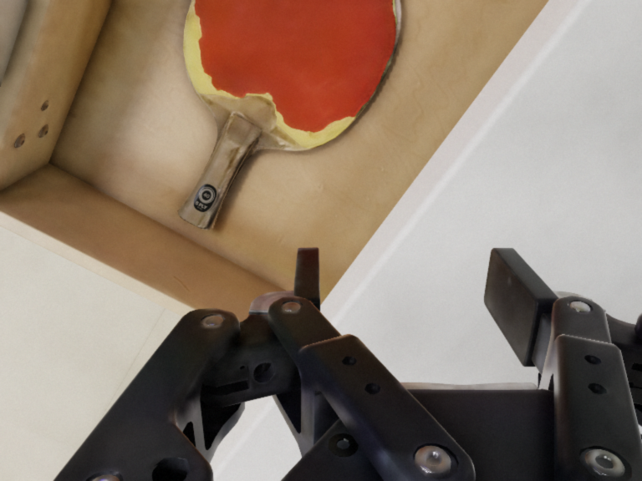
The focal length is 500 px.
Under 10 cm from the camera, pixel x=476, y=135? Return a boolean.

false

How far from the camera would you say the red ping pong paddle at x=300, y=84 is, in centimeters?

38.3 cm

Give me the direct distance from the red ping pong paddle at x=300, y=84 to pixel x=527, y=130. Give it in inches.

7.7 in

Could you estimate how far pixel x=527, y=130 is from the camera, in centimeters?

24.3 cm

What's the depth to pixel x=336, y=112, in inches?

15.5 in

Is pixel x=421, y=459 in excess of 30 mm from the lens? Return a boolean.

true

